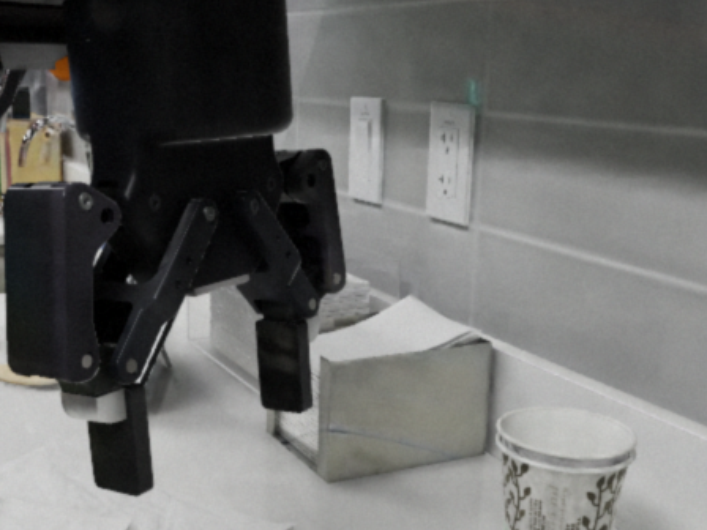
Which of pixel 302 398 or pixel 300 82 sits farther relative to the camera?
pixel 300 82

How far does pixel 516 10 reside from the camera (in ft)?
2.87

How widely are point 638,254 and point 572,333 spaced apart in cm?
10.4

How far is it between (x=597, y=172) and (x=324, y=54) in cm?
50.0

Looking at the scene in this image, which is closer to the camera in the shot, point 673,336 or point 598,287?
point 673,336

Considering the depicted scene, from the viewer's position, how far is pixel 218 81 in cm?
31.0

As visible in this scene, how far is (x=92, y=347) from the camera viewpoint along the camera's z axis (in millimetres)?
294

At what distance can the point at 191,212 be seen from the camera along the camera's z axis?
326 mm

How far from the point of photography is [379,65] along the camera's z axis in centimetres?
108.8

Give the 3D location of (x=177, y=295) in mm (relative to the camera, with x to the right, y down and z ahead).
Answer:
(-57, 10, 319)

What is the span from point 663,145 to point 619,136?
0.05m

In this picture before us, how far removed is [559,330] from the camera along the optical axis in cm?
85.0

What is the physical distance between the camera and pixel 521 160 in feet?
2.89

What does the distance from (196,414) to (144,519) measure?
0.25m

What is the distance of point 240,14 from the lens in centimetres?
31.2

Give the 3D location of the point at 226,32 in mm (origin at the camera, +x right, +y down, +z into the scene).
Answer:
(-40, -72, 309)

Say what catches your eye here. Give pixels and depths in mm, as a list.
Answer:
- napkin holder (423, 418): 871 mm

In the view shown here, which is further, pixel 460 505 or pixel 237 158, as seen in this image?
pixel 460 505
